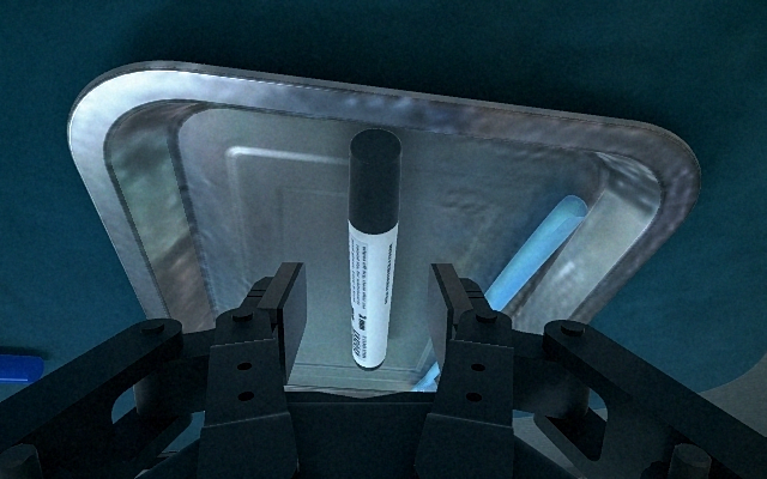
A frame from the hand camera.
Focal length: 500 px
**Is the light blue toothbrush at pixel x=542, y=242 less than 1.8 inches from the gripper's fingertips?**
No.

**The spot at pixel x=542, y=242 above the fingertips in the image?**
Yes.

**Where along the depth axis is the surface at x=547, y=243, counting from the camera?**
7.1 inches.

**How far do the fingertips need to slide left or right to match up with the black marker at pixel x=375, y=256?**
Right: 0.1 inches.

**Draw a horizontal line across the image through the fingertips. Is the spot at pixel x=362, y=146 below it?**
No.

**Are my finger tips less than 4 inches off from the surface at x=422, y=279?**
Yes.

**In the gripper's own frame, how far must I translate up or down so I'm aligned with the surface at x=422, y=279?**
Down: 0.7 inches.

